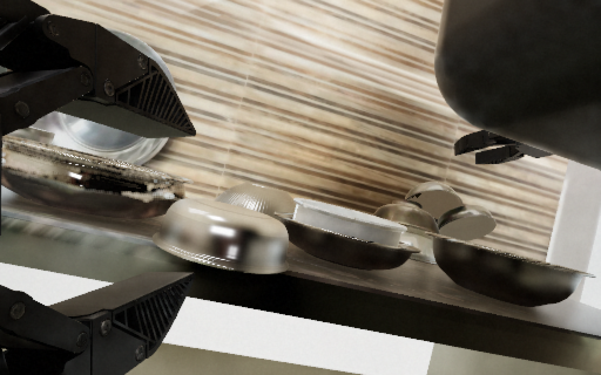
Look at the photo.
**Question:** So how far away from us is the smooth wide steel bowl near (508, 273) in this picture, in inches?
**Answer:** Approximately 15.4 in.

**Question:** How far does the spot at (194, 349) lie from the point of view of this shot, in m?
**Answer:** That's 0.762 m.

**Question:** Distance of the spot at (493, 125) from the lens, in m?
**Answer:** 0.175 m, roughly.

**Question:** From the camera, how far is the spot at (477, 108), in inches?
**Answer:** 6.7 in.

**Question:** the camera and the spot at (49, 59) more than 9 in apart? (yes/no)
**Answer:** no

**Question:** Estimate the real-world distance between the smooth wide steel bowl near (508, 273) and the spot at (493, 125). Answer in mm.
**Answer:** 280 mm

